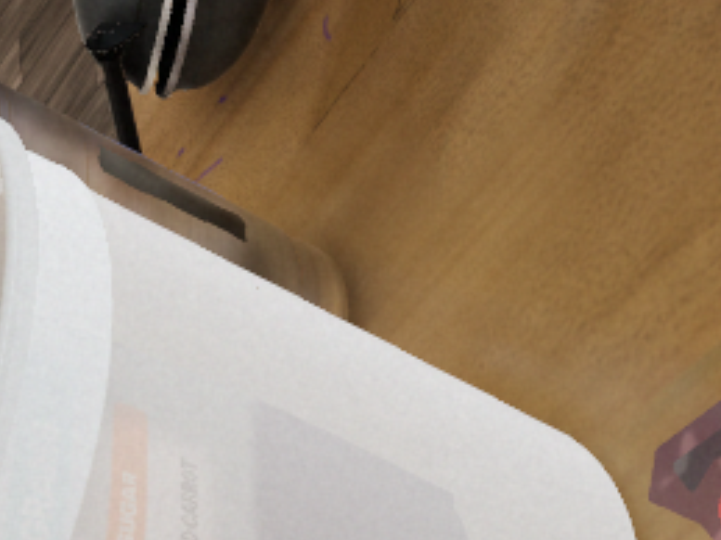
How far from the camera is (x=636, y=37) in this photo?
341 mm

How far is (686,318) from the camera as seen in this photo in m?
0.30

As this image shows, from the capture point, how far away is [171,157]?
1.673 feet

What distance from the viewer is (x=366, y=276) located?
0.39 metres

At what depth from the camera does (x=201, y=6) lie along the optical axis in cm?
45.7

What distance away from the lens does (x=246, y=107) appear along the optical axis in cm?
47.8

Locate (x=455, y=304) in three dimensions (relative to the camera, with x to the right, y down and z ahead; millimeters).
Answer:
(22, 8, 360)

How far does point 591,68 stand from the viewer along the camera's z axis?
13.76 inches

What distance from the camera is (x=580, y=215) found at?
1.101ft

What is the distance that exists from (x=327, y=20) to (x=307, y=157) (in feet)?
0.15

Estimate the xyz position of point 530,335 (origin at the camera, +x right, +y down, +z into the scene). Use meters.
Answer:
(0.037, 0.014, 0.335)

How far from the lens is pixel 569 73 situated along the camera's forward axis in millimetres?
355

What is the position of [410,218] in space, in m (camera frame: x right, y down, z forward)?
(0.012, -0.013, 0.386)
